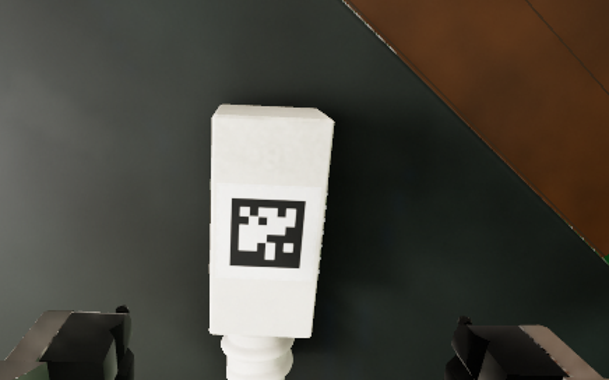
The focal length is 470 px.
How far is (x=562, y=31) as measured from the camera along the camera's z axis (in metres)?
0.90

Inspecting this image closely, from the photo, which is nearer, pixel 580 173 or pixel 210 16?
pixel 210 16

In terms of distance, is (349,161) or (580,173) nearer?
(349,161)

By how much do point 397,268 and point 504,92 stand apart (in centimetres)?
84.0

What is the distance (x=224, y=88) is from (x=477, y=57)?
83.9 centimetres

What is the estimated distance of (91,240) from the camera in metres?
0.15

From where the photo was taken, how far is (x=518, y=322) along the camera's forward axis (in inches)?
6.87

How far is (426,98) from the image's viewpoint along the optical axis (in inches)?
5.91

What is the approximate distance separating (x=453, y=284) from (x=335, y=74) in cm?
8.3

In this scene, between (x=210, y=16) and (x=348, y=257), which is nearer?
(x=210, y=16)

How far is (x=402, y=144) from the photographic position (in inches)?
6.01

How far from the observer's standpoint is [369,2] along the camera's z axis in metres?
0.85

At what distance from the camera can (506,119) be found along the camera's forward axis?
0.93 m

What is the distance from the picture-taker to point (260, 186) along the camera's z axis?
12.0cm

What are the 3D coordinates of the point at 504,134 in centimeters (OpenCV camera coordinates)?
(36.4, -9.5, 93.6)

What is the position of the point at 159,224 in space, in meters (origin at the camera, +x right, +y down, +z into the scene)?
(-0.049, 0.011, 0.150)

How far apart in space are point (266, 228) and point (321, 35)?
0.06m
